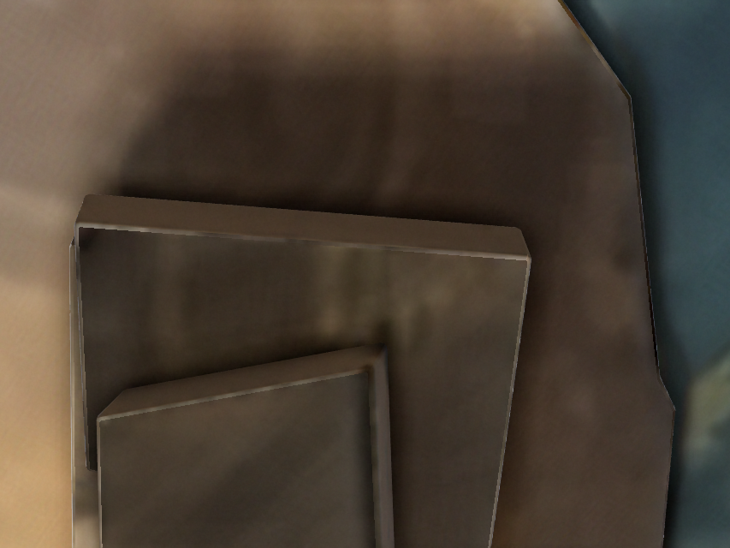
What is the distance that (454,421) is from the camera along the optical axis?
0.115 meters

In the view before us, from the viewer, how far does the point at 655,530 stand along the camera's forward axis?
140mm

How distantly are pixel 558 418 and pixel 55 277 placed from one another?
6.4 cm

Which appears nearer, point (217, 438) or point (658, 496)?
point (217, 438)

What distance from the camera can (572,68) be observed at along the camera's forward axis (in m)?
0.112

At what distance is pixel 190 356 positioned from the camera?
10.9 cm

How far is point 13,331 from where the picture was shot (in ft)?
0.396

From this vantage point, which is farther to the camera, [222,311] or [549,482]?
[549,482]

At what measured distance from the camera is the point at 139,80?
0.358ft

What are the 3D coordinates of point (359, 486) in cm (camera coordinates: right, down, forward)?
(-0.1, 2.2, 11.0)

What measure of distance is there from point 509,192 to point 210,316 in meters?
0.037

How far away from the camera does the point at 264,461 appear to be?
0.352 feet

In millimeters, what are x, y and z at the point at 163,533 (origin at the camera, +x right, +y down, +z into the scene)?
(-21, 28, 110)

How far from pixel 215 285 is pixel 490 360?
0.030 meters

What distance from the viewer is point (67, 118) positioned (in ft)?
0.362

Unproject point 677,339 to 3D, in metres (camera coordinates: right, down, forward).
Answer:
(0.041, 0.009, 0.137)

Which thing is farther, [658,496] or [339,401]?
[658,496]

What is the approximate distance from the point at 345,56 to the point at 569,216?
3.2cm

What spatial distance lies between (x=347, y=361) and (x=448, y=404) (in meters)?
0.014

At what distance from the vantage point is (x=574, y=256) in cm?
12.2

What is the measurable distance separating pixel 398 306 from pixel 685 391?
0.173ft
